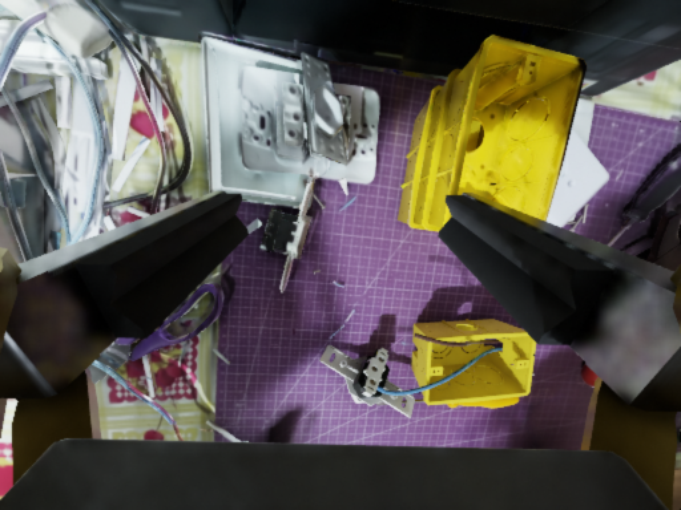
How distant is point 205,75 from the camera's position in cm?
18.4

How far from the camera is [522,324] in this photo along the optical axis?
0.060 m

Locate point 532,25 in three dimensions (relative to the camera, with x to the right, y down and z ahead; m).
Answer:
(0.149, -0.177, 0.185)

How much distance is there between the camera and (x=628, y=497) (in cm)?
1.6

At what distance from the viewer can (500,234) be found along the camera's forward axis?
2.72 inches

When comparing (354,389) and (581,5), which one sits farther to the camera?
(354,389)

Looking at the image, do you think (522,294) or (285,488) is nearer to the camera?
(285,488)

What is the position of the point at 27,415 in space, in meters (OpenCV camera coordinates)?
(-0.056, 0.029, 0.043)

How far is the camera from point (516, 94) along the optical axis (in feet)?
0.536

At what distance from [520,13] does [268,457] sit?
238 mm

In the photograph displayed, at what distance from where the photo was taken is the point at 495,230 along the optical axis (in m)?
0.071

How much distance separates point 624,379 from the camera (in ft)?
0.147

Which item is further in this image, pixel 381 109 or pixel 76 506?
pixel 381 109

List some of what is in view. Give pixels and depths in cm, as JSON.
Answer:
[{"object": "yellow box", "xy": [502, 69], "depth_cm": 14.2}, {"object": "purple handled scissors", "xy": [108, 357], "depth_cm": 21.2}, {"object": "white strips", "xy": [73, 194], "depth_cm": 19.3}]

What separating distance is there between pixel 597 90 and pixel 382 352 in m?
0.318

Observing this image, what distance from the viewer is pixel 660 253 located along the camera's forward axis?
24.8cm

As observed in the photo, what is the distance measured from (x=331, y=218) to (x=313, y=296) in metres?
0.078

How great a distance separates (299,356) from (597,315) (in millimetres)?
232
